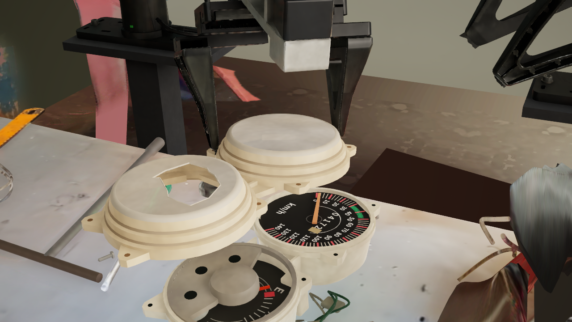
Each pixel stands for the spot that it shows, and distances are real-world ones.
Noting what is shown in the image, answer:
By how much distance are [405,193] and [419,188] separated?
28mm

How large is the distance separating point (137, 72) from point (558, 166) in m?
0.707

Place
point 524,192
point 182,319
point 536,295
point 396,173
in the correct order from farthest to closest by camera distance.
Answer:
point 396,173
point 182,319
point 536,295
point 524,192

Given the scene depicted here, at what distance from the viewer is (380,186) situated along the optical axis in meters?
1.374

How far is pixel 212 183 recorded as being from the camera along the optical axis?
0.496 metres

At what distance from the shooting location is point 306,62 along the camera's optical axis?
435mm

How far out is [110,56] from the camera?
988 millimetres

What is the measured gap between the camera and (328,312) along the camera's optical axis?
521mm

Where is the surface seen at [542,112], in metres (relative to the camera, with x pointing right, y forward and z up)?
(0.273, 0.778, 0.051)

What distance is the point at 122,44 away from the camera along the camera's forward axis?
0.996 m

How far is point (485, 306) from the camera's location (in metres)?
0.413

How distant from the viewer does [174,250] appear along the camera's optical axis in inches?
16.35

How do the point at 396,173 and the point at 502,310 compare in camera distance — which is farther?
the point at 396,173

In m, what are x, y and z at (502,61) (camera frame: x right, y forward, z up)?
(0.118, 0.399, 0.055)

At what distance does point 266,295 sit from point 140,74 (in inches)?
22.91

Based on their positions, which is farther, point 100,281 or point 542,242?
point 100,281

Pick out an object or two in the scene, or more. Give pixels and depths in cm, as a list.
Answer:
- hacksaw blade [15,124]: 82.7 cm
- round grey dial plate [221,272]: 49.4 cm
- coiled wire [8,195]: 68.7 cm

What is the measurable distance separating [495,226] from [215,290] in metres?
0.876
